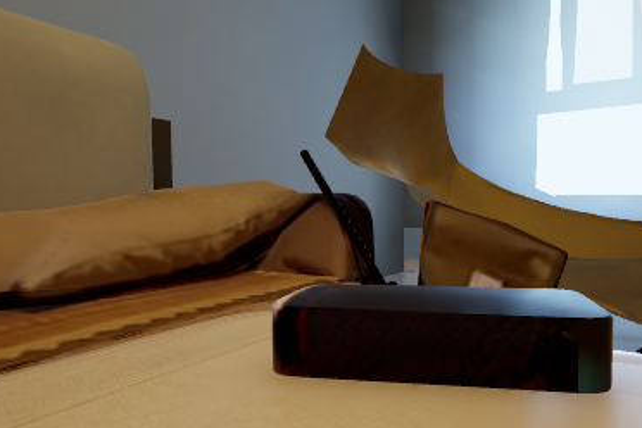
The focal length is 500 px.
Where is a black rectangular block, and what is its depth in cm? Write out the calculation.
Position in the image: (522, 321)
Opposite edges: (272, 333), (612, 342)
Apparent span = √((612 − 272)² + (342 − 333)²) = 340 px
Real span ≈ 10.3 cm
Depth = focal length × real span / apparent span = 500 × 10.3 / 340 = 15.1 cm
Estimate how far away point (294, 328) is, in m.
0.16
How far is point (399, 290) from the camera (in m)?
0.18
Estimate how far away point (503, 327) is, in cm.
14.9
